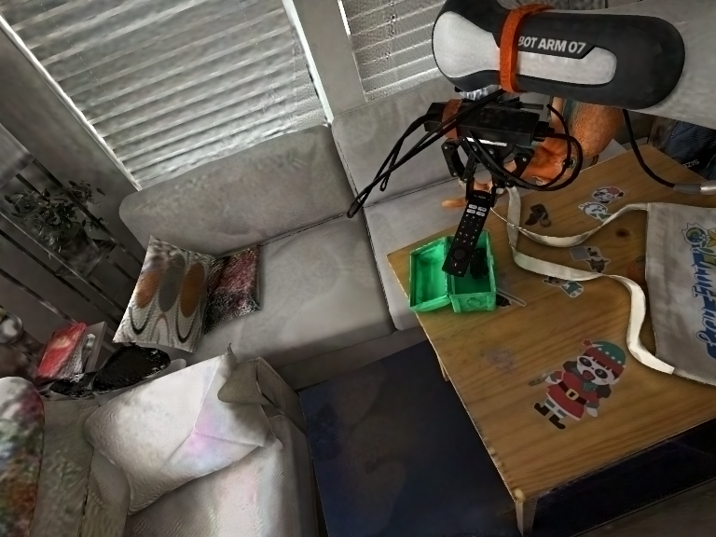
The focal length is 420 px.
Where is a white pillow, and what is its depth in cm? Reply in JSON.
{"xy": [147, 428], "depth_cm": 128.4}
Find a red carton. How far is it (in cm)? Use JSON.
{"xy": [49, 365], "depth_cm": 155.2}
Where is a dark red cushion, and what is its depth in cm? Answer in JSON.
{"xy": [240, 290], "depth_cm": 163.2}
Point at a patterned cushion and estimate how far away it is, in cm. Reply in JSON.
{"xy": [164, 294], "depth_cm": 157.5}
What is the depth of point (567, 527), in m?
0.937
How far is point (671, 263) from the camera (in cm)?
70.0
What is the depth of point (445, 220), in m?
1.635
